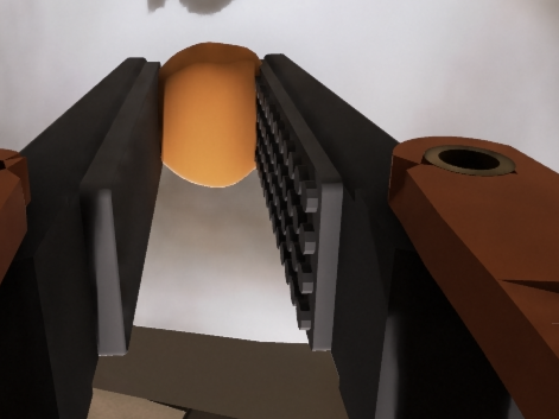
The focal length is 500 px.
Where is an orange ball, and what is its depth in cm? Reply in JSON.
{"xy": [210, 72], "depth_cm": 9.2}
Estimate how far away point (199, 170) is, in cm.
9.8
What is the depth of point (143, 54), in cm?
13.9
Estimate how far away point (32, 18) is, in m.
0.11
